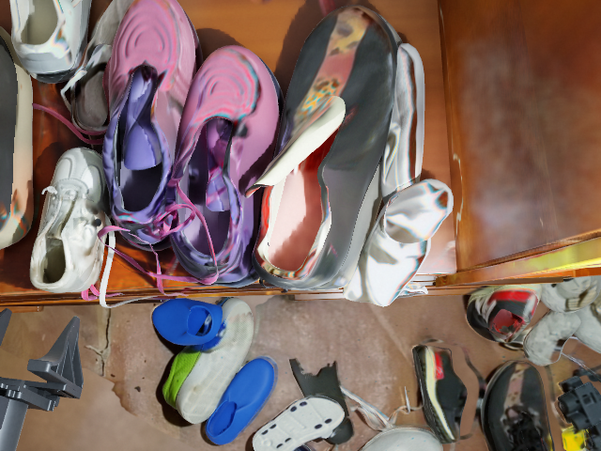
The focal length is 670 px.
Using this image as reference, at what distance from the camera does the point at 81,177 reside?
765mm

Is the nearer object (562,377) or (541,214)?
(541,214)

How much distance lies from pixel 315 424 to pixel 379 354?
0.196m

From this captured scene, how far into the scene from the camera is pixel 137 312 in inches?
57.09

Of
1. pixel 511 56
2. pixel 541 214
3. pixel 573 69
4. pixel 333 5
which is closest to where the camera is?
pixel 573 69

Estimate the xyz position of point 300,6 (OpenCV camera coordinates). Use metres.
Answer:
(0.001, -0.271, 0.832)

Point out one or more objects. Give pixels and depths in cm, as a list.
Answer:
- white sneaker (60, 268): 78.2 cm
- black shoe (447, 393): 133.9 cm
- pink purple sneaker (130, 165): 72.9 cm
- green white shoe (198, 366): 136.3 cm

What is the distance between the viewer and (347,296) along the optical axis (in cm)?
77.4

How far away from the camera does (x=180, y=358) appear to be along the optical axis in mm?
1408

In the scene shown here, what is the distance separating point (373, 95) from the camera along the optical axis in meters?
0.753

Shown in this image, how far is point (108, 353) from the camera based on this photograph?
56.77 inches

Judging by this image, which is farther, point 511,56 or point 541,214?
point 511,56

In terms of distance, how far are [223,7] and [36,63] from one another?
0.768ft

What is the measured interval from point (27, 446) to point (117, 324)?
1.038 ft

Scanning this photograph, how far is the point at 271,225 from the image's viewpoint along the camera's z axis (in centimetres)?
75.5

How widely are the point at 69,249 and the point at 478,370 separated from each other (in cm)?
96.0

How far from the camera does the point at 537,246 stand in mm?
479

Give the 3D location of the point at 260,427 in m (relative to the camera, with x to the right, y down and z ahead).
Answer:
(-0.084, 0.424, 1.413)
